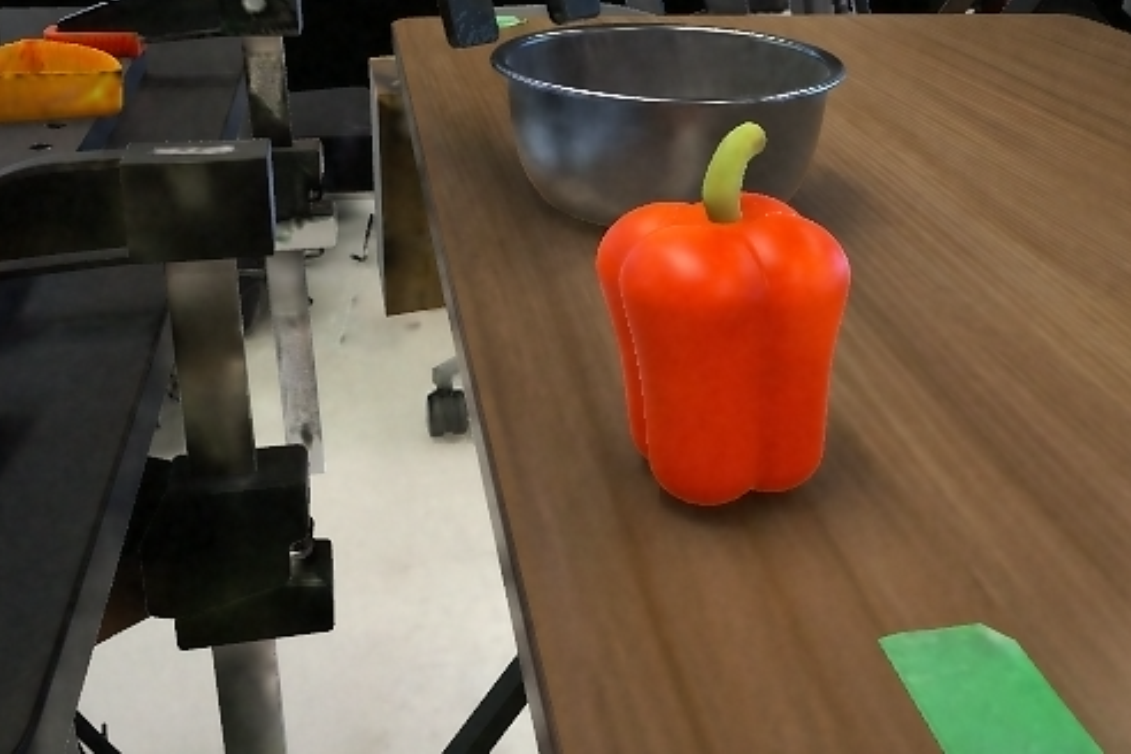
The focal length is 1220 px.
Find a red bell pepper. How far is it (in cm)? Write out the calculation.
Location: (716, 387)
Edge pixels: (704, 179), (770, 491)
Span in the image = √((770 - 704)² + (491 - 179)²) = 319 px
Physical span ≈ 6.3 cm
Distance = focal length × physical span / span in the image = 1220 × 6.3 / 319 = 24.1 cm
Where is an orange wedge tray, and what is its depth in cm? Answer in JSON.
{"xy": [70, 88], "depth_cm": 42.3}
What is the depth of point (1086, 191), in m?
0.452
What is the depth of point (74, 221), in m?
0.288
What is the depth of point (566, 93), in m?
0.363
